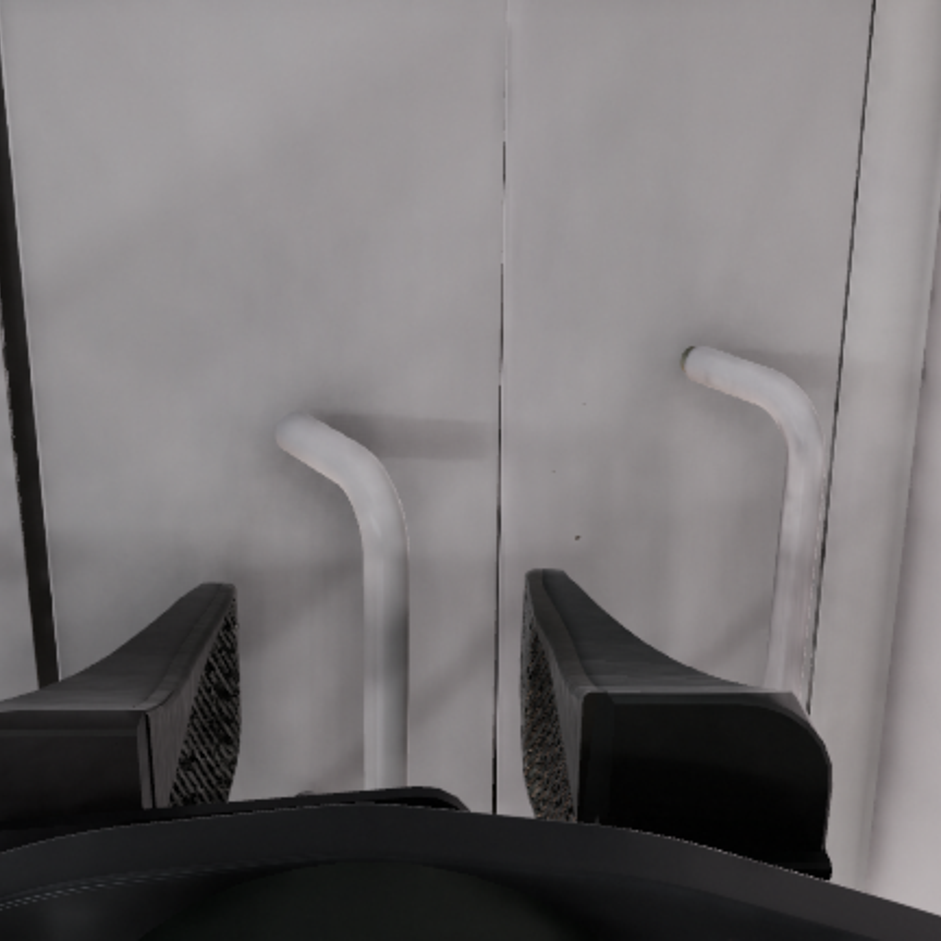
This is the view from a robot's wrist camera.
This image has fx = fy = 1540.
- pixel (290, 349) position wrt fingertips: 0.5 inches to the left; 1.6 inches up; 0.5 inches forward
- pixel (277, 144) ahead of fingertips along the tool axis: 0.5 inches
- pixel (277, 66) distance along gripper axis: 0.5 inches
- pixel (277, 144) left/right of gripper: Left
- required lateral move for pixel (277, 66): Left
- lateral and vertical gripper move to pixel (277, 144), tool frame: 0.6 inches to the left; 2.8 inches up
